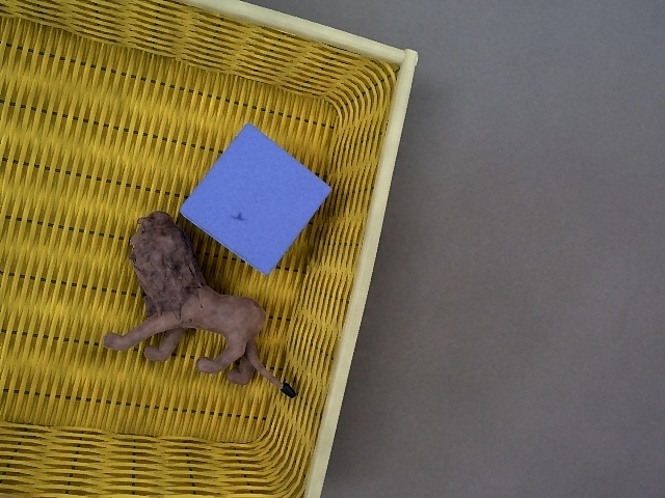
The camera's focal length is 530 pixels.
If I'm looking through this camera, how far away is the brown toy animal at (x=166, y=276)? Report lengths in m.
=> Approximately 0.304 m.
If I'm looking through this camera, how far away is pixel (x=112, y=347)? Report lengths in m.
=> Approximately 0.299 m.
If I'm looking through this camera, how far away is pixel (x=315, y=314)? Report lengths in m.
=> Approximately 0.341 m.
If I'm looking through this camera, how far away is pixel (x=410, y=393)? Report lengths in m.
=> Approximately 0.388 m.
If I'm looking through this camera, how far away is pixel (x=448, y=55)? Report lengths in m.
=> Approximately 0.390 m.
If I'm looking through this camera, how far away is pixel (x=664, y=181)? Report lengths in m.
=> Approximately 0.438 m.
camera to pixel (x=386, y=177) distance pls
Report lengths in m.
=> Approximately 0.309 m.
